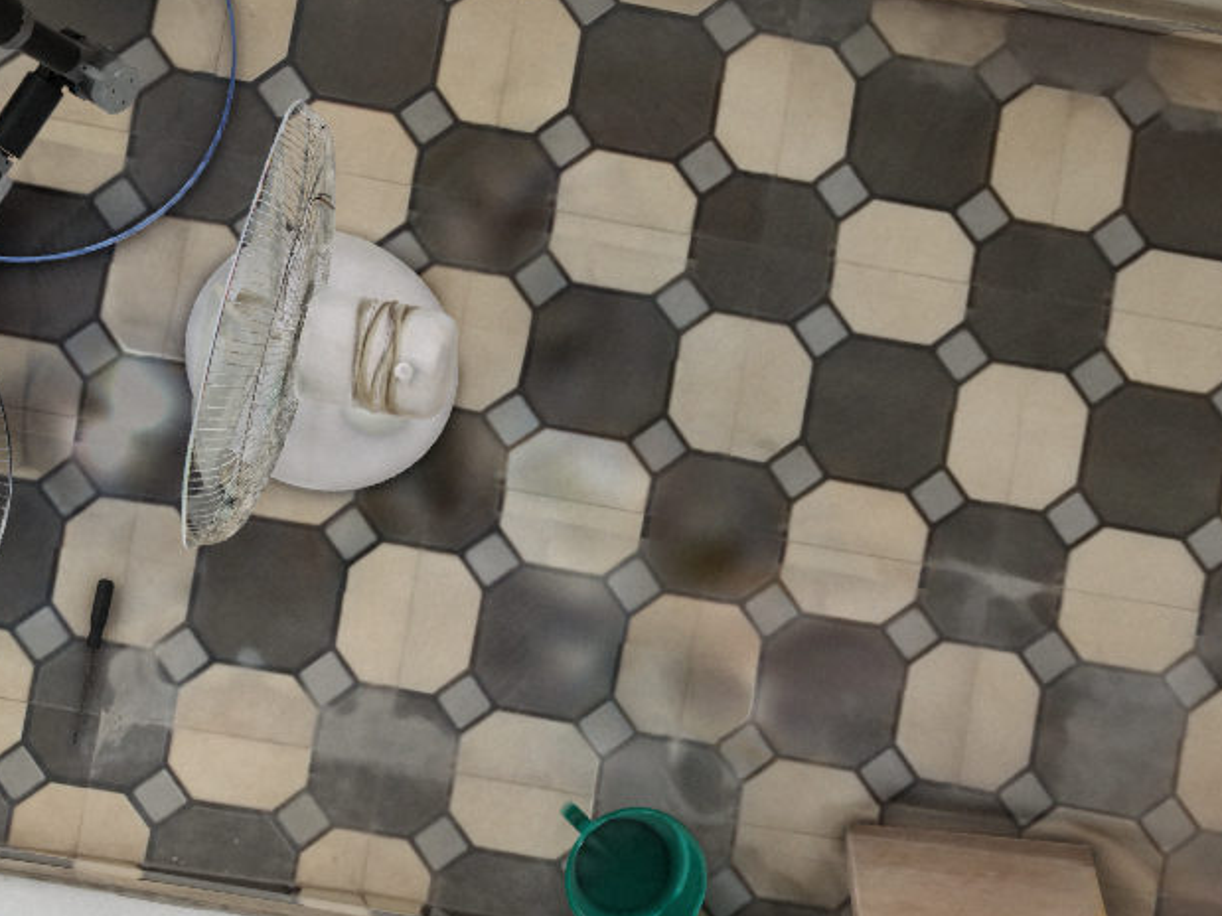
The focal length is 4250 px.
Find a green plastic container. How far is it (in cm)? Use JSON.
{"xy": [658, 885], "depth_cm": 442.1}
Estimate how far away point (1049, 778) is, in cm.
446.2
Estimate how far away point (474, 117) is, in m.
4.45
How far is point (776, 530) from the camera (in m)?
4.45
